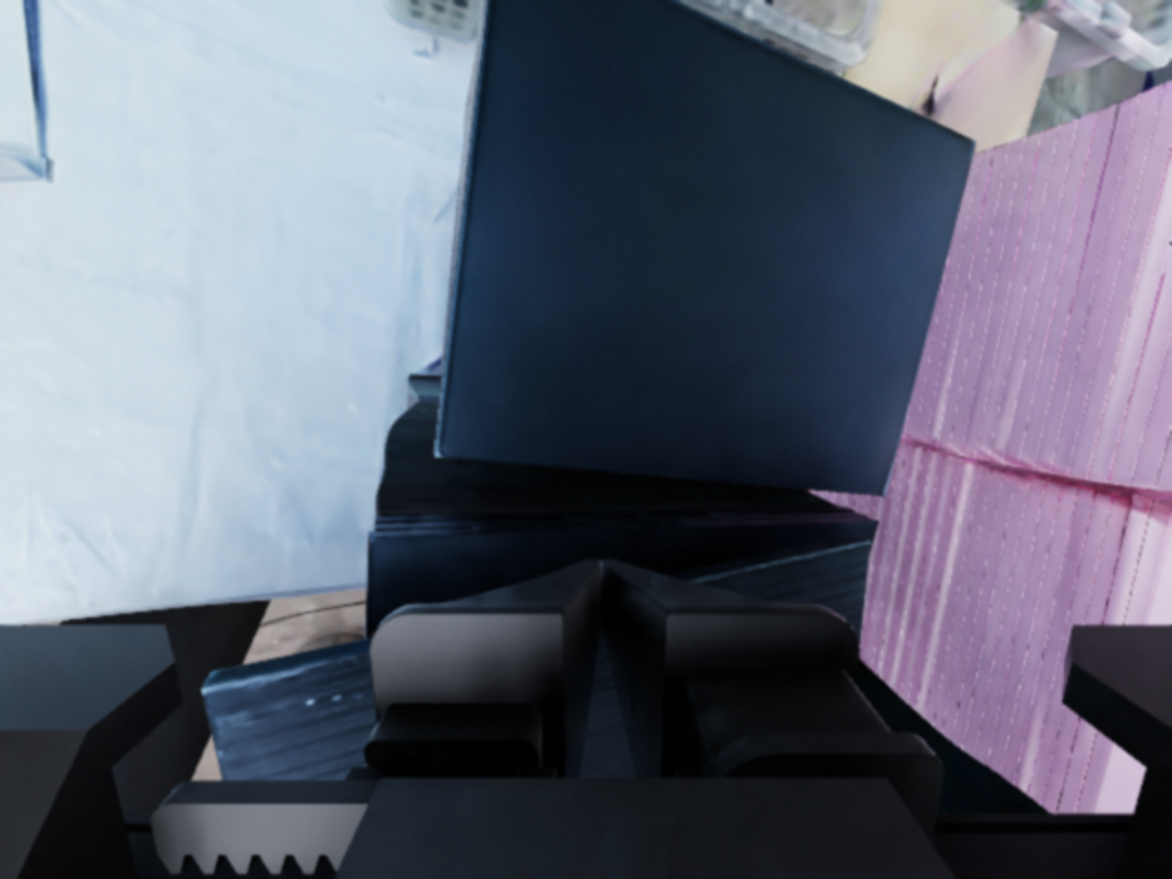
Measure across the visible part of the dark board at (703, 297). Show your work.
Physical span ≈ 16.1 cm
Endpoints: (683, 479), (735, 27)
Span in pixels = √((735 − 683)² + (479 − 27)²) = 455 px
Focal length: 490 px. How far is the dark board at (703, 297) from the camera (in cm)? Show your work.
Depth = focal length × physical span / span in pixels = 490 × 16.1 / 455 = 17.3 cm
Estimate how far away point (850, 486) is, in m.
0.224
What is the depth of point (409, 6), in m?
0.348
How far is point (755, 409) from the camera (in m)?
0.200
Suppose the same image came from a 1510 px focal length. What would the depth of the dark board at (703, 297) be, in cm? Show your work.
Depth = focal length × physical span / span in pixels = 1510 × 16.1 / 455 = 53.4 cm
